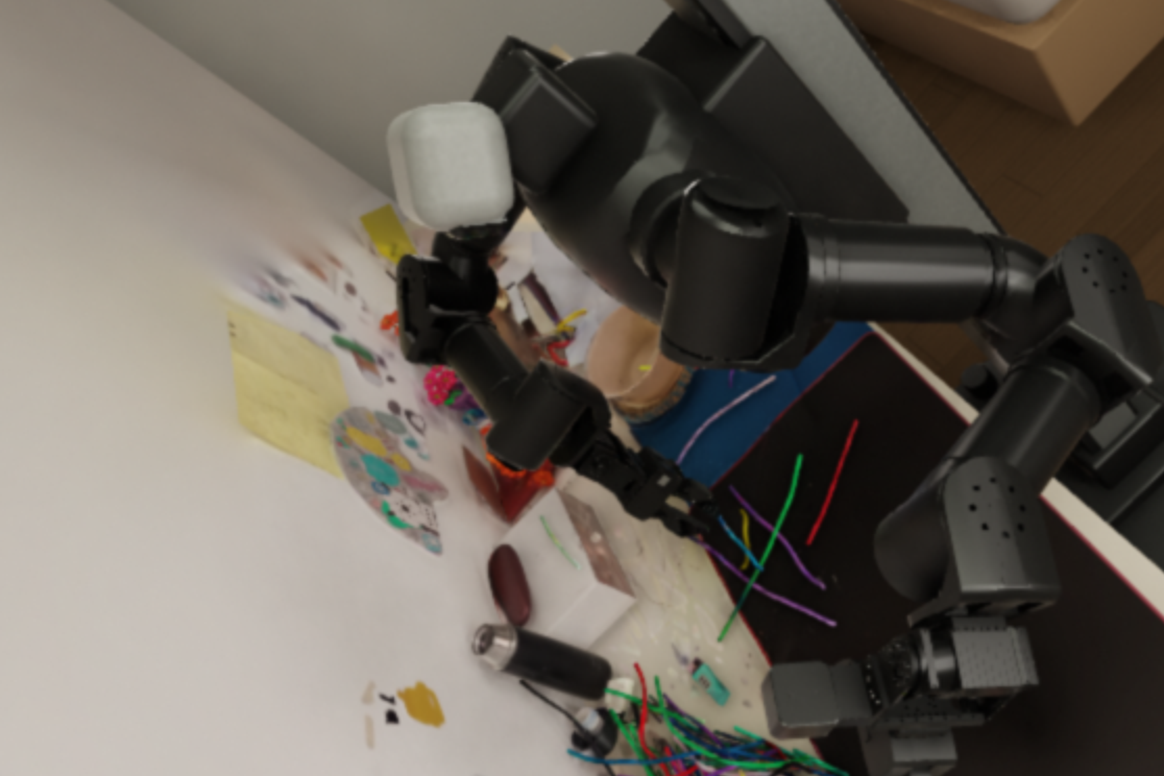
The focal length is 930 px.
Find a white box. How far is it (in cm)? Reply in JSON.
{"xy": [572, 595], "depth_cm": 138.8}
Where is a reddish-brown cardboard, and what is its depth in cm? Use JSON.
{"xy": [516, 493], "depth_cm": 171.7}
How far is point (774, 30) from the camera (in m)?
0.83
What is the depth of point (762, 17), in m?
0.82
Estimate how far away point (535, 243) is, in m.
2.10
